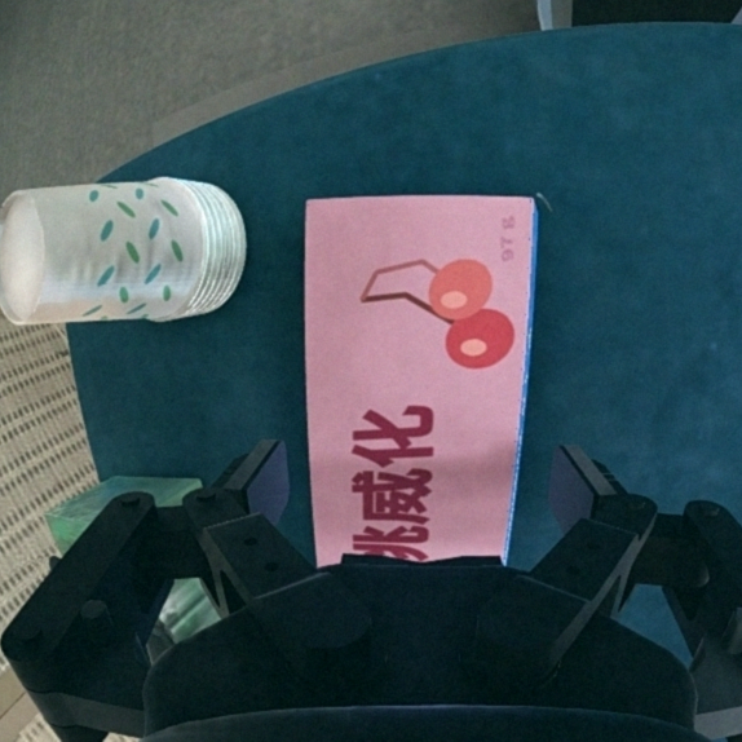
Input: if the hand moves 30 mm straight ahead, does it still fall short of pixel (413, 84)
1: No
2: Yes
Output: 2
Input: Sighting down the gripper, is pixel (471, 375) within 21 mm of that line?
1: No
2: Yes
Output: 1
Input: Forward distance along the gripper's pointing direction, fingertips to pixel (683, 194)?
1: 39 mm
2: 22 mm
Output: 1
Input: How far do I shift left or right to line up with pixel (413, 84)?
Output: Left: 3 mm.
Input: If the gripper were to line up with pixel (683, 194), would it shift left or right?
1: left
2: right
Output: 2
